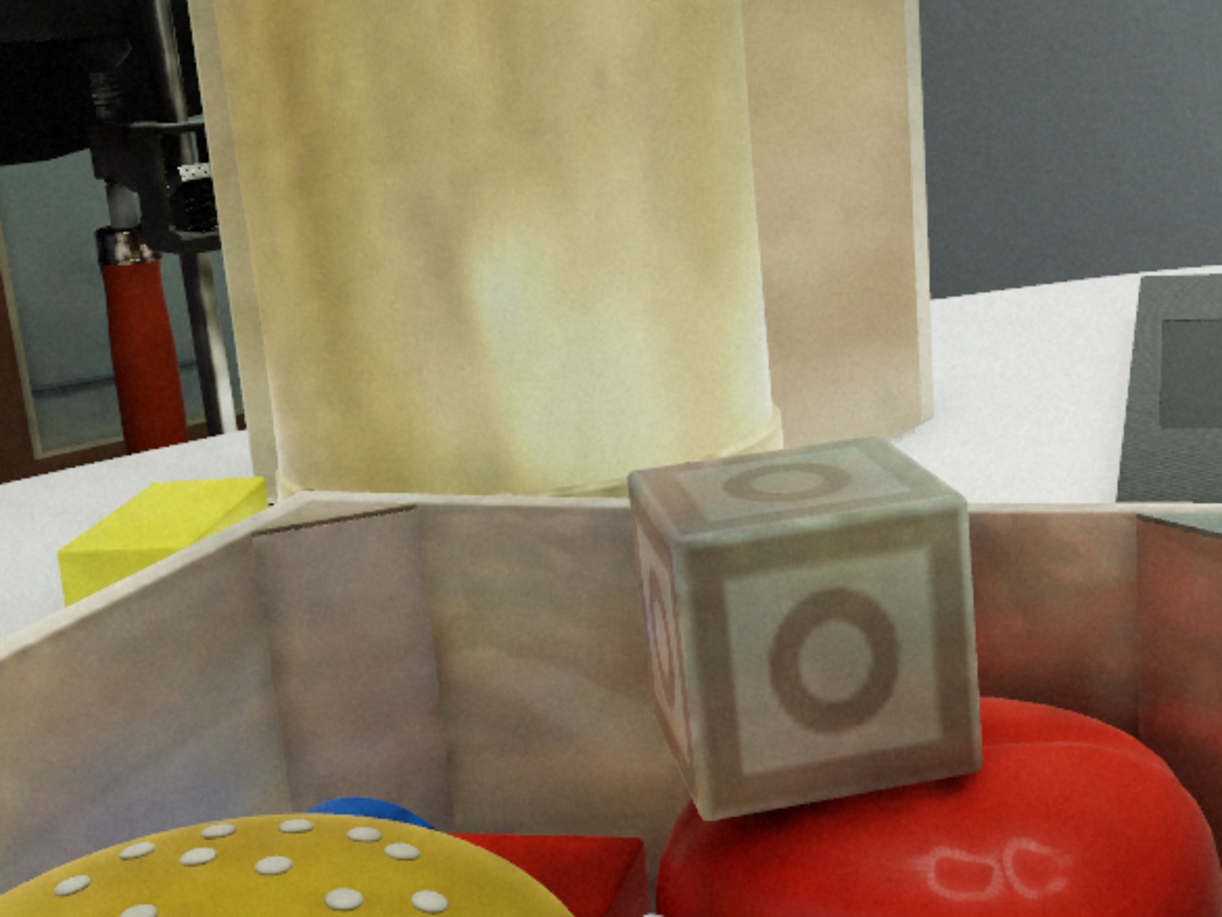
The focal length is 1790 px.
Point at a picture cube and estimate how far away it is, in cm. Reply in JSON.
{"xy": [750, 652], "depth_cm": 17.0}
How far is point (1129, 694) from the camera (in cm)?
21.1
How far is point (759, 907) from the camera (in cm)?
17.1
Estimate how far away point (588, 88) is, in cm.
27.9
